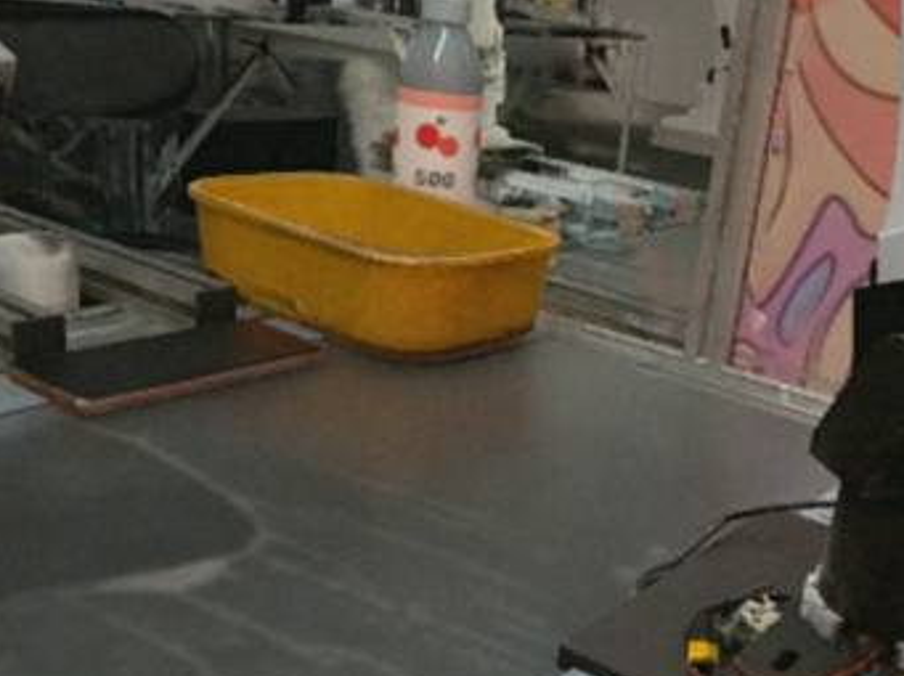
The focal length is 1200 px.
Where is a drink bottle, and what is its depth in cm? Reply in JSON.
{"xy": [436, 125], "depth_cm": 88.3}
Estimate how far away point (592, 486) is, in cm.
59.8
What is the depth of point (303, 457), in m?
0.590
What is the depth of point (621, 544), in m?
0.541
